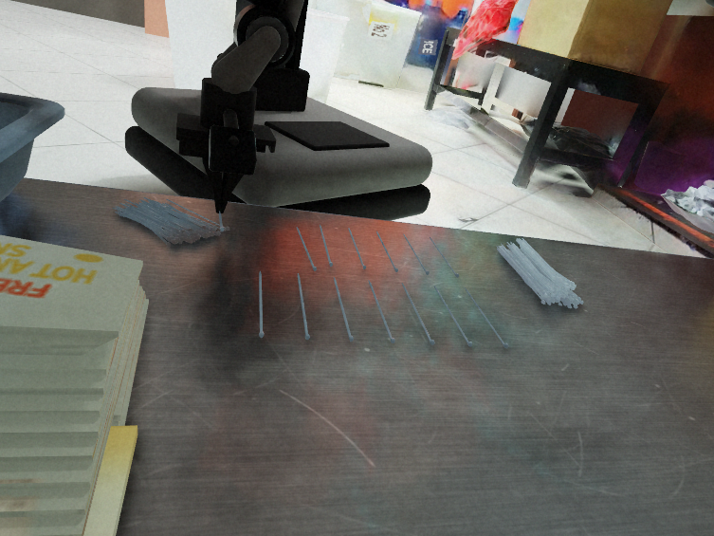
less depth (point column 282, row 1 vs point column 7, row 430): Point column 7, row 430
point column 267, row 90-point column 76, row 295 closer to camera: Point column 76, row 295
dist point column 163, row 234 to point column 324, row 143: 38 cm
distance camera to point column 77, row 426: 26 cm
camera range to point column 324, row 143: 82 cm
point column 163, row 234 range from camera: 53 cm
